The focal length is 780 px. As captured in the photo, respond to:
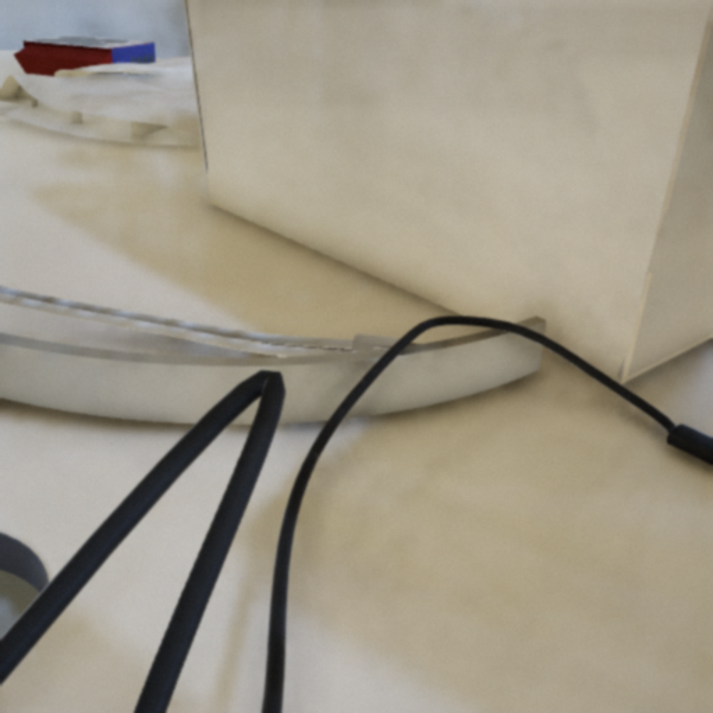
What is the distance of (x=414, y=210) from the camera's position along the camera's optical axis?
35.6cm

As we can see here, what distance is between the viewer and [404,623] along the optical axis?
0.604 feet

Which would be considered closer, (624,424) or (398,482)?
(398,482)

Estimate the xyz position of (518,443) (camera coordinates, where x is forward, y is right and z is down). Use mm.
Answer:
(258, 54, 29)

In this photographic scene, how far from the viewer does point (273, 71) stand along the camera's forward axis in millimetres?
406

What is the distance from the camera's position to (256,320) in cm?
33.6

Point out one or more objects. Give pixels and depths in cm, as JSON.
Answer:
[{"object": "white folded cloth", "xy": [163, 120], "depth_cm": 63.7}, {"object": "black cable", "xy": [13, 648], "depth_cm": 8.8}]

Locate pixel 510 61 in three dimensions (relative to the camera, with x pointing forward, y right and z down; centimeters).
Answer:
(29.7, 5.8, -11.2)

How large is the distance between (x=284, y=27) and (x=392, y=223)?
11.6cm

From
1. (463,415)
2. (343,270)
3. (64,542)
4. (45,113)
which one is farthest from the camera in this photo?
(45,113)

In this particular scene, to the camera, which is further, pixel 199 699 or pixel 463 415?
pixel 463 415

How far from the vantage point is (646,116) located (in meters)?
0.26

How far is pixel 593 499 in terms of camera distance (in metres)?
0.23

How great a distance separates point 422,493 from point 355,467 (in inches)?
0.91

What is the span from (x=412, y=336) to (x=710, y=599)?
119 mm

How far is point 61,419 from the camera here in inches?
10.09

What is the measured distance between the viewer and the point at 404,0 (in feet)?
1.07

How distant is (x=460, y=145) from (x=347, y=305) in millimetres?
86
